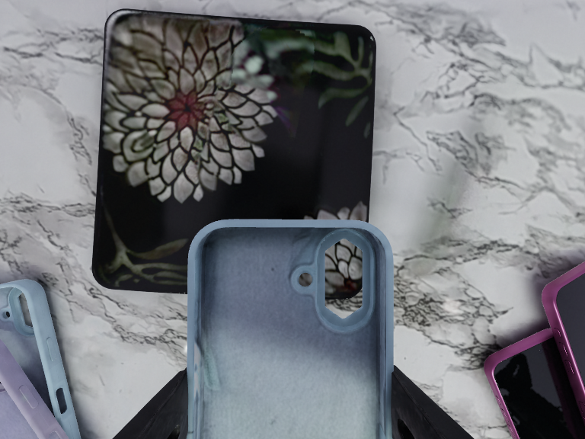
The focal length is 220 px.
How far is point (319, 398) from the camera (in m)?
0.088
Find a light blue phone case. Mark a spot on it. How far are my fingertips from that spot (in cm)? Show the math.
Where the fingertips would meet: pixel (290, 379), depth: about 8.5 cm
Light blue phone case: pixel (236, 383), depth: about 8.8 cm
Forward = object depth - fingertip depth = 8.8 - 8.5 = 0.3 cm
Right of the fingertips: about -2.2 cm
Down from the fingertips: about 0.4 cm
Total distance = sqrt(forward^2 + right^2 + down^2) = sqrt(0.3^2 + (-2.2)^2 + 0.4^2) = 2.3 cm
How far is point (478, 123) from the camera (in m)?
0.182
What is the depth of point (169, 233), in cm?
16.7
